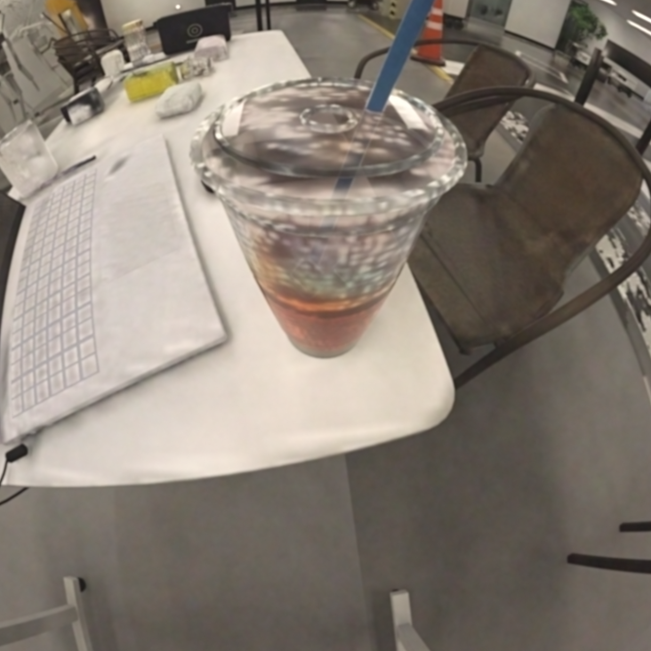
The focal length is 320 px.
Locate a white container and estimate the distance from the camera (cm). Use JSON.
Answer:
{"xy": [25, 148], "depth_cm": 27.7}

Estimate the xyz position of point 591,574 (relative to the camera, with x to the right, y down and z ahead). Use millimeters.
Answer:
(888, 828, 577)

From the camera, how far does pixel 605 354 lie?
3.143ft

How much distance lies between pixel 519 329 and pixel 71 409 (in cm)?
64.3

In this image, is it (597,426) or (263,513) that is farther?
(597,426)

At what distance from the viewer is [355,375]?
0.217 m

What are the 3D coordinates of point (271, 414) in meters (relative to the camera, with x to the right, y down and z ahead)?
(-0.036, 0.058, 0.203)

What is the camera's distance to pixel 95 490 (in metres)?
0.724

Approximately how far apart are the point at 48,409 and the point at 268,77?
626 millimetres

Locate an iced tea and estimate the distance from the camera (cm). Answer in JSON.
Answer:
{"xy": [324, 177], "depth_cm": 8.0}

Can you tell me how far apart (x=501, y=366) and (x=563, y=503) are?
516 mm

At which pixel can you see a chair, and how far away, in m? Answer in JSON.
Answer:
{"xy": [498, 272], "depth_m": 0.597}

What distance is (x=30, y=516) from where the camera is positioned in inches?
25.17

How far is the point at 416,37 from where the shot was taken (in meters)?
0.081

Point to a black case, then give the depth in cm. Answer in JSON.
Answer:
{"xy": [179, 30], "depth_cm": 59.7}

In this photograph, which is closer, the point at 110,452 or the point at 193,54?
the point at 110,452

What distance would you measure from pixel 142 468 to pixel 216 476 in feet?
0.175

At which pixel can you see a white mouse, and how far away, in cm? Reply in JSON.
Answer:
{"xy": [170, 97], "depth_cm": 38.9}

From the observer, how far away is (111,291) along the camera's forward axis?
23.2cm

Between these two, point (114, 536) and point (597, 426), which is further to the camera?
point (597, 426)

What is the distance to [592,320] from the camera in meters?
1.031

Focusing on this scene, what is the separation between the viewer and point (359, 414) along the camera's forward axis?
0.204m
